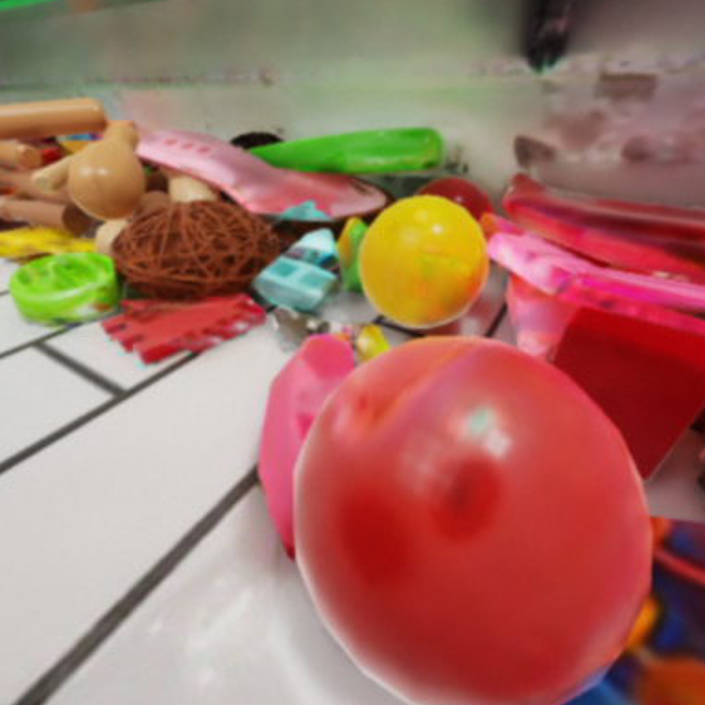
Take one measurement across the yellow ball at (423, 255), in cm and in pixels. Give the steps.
True span ≈ 6.0 cm
Opposite edges: (423, 196), (423, 328)
Span in the image = 328 - 196 = 132 px
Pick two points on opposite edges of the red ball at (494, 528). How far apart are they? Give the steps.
True span ≈ 5.4 cm
Opposite edges: (293, 528), (651, 528)
Span in the image = 651 - 293 = 358 px
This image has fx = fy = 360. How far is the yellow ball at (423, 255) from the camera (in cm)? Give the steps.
Depth = focal length * true span / span in the image = 360 * 6.0 / 132 = 16.4 cm
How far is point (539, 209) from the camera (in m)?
0.199
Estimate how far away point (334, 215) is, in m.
0.230
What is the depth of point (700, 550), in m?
0.088
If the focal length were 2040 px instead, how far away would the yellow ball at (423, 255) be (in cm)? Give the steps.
Depth = focal length * true span / span in the image = 2040 * 6.0 / 132 = 92.7 cm
